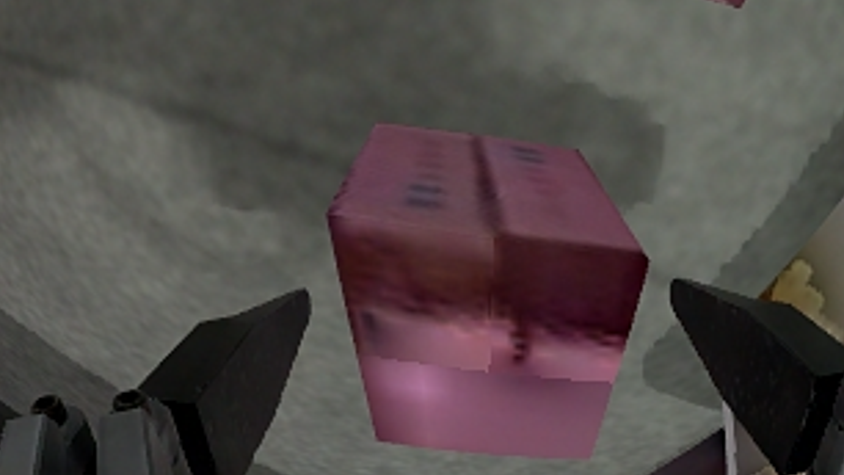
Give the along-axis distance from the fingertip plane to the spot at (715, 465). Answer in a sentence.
The along-axis distance from the fingertips to the spot at (715, 465) works out to 2.4 in.
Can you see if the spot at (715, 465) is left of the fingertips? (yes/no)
No
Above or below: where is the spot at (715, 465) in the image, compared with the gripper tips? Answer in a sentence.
In the image, the spot at (715, 465) is below the gripper tips.
